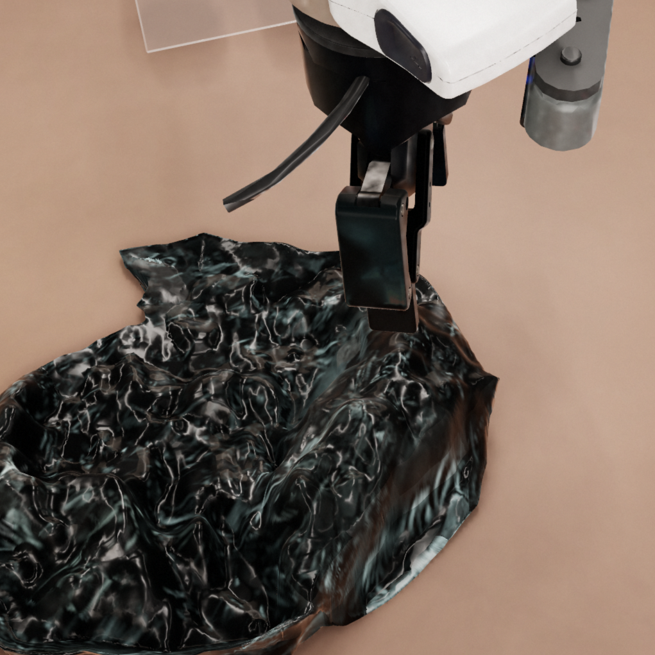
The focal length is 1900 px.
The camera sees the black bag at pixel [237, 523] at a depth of 4 feet.
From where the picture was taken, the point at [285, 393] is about 5 feet away.
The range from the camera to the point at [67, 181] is 5 feet.
